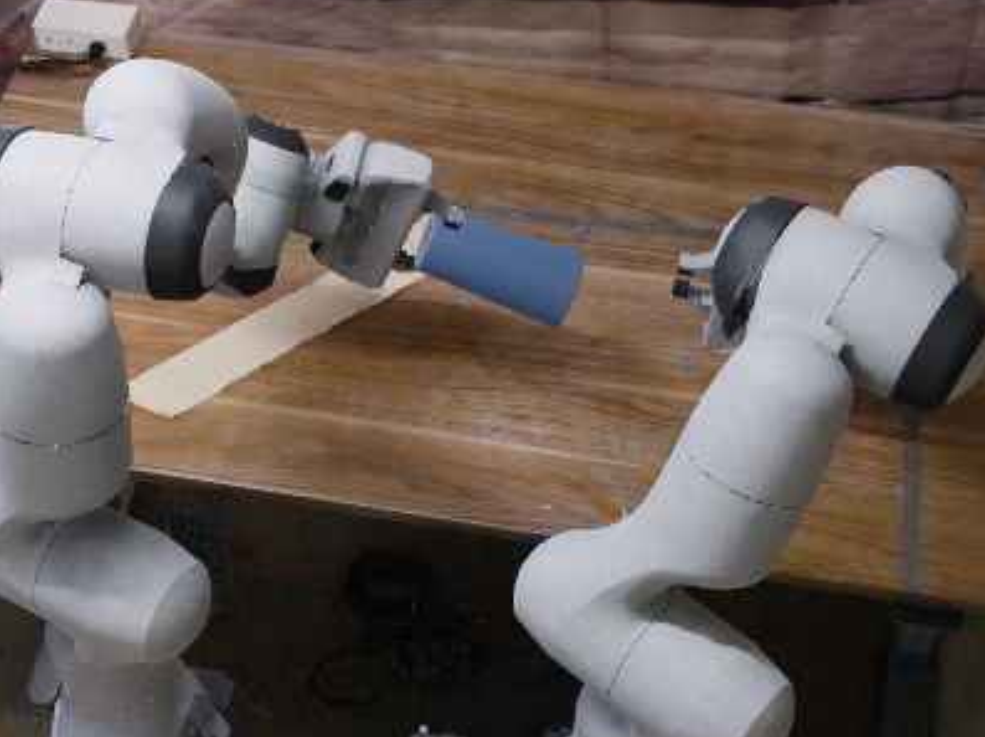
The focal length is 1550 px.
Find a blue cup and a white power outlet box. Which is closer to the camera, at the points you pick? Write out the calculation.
Blue cup: pixel (487, 254), depth: about 165.5 cm
White power outlet box: pixel (105, 35), depth: about 217.8 cm
Compare the depths: 165.5 < 217.8
Closer to the camera: blue cup
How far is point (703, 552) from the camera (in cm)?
117.1
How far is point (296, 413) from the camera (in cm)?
184.5
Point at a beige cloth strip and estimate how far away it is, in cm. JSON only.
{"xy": [172, 380], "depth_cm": 187.6}
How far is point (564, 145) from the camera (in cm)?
209.1
